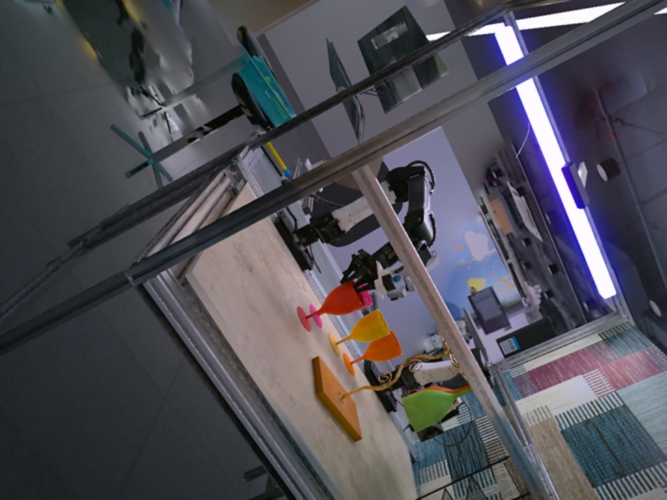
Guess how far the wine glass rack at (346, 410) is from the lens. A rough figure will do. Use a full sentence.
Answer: The distance between the lens and the wine glass rack at (346, 410) is 5 feet.
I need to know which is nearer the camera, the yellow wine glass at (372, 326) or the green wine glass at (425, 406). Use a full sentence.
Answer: Measured from the camera, the closer of the yellow wine glass at (372, 326) and the green wine glass at (425, 406) is the green wine glass.
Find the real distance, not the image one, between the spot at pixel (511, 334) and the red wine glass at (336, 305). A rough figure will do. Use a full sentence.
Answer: distance from the spot at pixel (511, 334) to the red wine glass at (336, 305) is roughly 4 feet
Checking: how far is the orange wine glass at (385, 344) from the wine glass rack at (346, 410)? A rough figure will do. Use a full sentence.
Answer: The estimated distance from the wine glass rack at (346, 410) to the orange wine glass at (385, 344) is 1 foot.
